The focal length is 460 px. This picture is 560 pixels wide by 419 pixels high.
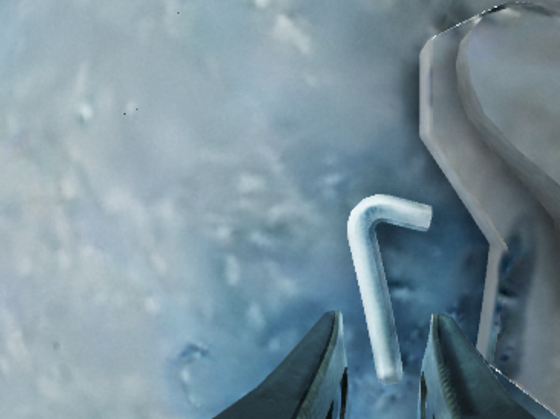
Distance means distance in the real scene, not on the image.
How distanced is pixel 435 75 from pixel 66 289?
0.354 feet

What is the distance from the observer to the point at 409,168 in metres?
0.103

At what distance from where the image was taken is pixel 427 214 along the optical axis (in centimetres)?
9.8

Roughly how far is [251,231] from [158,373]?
0.155ft

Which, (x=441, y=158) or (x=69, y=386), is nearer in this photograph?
(x=441, y=158)

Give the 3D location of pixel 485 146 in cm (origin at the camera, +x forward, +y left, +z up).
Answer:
(8.8, -4.2, 1.3)

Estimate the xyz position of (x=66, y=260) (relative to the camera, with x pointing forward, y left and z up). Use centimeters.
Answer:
(11.7, 5.9, -1.4)

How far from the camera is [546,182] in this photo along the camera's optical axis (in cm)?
7.5

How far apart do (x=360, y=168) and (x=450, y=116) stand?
25 mm

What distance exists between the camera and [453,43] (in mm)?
87

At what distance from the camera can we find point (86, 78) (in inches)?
4.42

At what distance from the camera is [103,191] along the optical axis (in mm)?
114

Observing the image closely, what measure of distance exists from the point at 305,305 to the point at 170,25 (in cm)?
7.7

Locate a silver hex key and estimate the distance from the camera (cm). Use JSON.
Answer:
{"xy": [375, 205], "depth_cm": 9.9}

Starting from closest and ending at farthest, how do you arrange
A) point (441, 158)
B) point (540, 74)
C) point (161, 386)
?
1. point (540, 74)
2. point (441, 158)
3. point (161, 386)

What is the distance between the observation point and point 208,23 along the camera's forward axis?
0.107 metres

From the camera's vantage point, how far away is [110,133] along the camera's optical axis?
11.2 centimetres

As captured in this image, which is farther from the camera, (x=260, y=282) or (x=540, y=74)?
(x=260, y=282)
